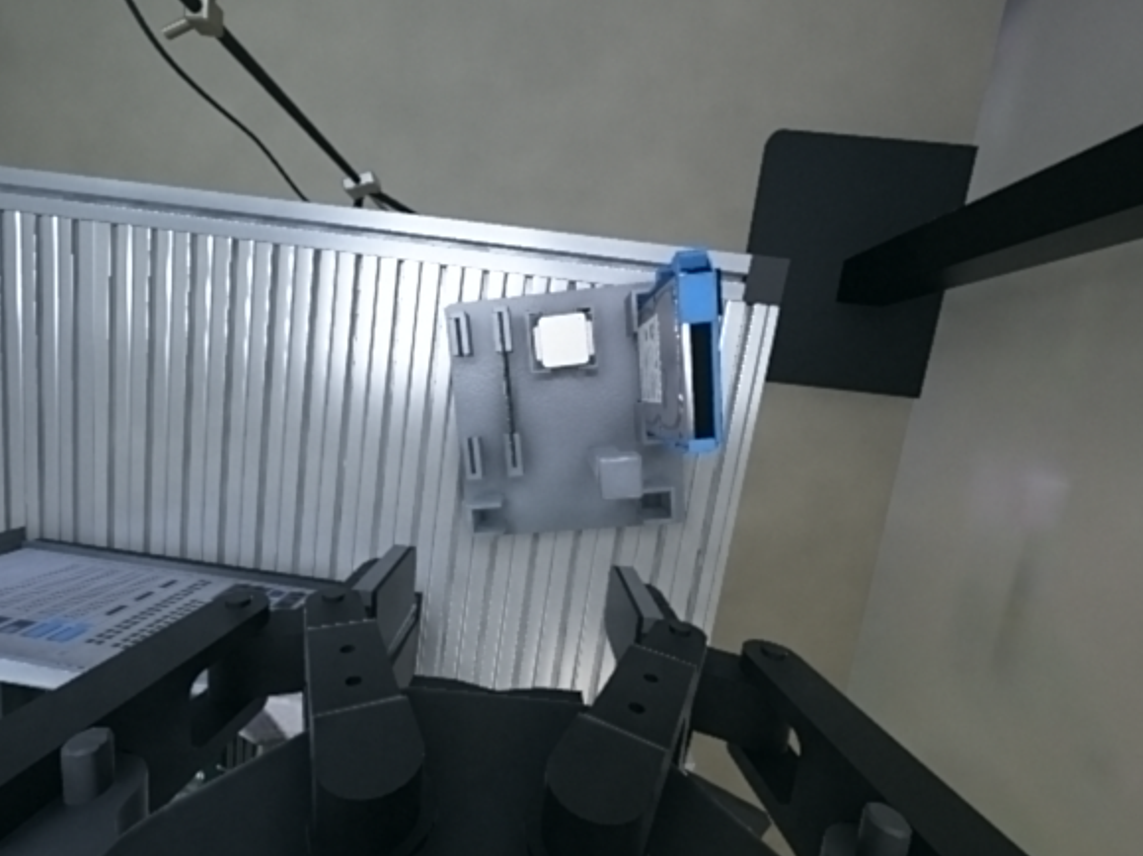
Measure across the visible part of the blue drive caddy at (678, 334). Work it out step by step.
Actual size: about 11.8 cm
Opposite edges: (678, 250), (678, 447)
Size in pixels = 447 - 250 = 197 px
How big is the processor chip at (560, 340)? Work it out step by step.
Actual size: about 5.1 cm
Opposite edges: (535, 343), (593, 337)
Size in pixels = sqrt((593 - 535)^2 + (343 - 337)^2) = 58 px
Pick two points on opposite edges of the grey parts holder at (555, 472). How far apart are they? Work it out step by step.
Actual size: about 22.3 cm
Opposite edges: (553, 292), (579, 530)
Size in pixels = sqrt((579 - 553)^2 + (530 - 292)^2) = 239 px
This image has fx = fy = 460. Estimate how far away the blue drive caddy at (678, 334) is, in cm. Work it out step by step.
Distance = focal length * actual size / size in pixels = 460 * 11.8 / 197 = 27.6 cm
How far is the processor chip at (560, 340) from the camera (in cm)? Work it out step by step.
Distance = focal length * actual size / size in pixels = 460 * 5.1 / 58 = 40.4 cm
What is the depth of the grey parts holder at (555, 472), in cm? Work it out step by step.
Distance = focal length * actual size / size in pixels = 460 * 22.3 / 239 = 42.9 cm
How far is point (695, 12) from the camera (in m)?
1.102
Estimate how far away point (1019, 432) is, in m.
0.909
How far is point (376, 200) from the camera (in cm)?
87.9
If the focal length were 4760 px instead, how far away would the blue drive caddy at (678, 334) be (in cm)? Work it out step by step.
Distance = focal length * actual size / size in pixels = 4760 * 11.8 / 197 = 285.1 cm
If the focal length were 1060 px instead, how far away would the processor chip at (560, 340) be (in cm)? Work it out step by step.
Distance = focal length * actual size / size in pixels = 1060 * 5.1 / 58 = 93.2 cm
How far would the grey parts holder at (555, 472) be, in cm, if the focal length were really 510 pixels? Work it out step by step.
Distance = focal length * actual size / size in pixels = 510 * 22.3 / 239 = 47.6 cm
